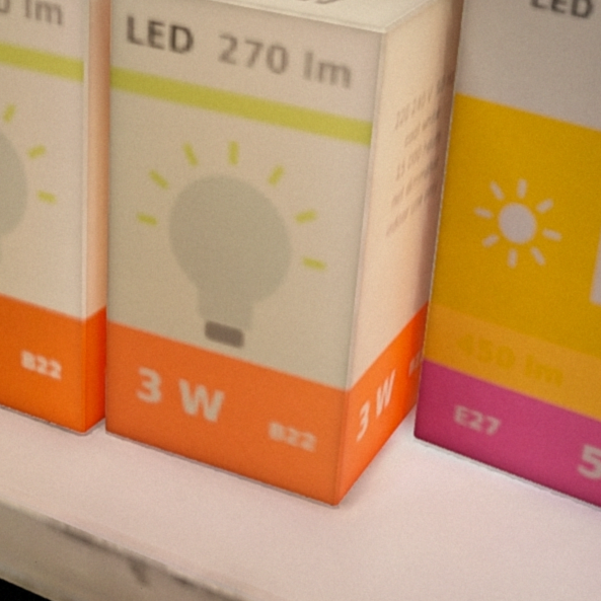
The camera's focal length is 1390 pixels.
Check which of the point at (346, 149) and the point at (398, 301) is farther from the camera. the point at (398, 301)
Give the depth of the point at (545, 99) relative to the camera. Give it in centimetres. 24.8 centimeters
From this vantage point, how far off is the point at (537, 437) in centimetres? 27.5 centimeters
What's the camera's distance to the point at (109, 123) in centimetres? 25.5 centimeters
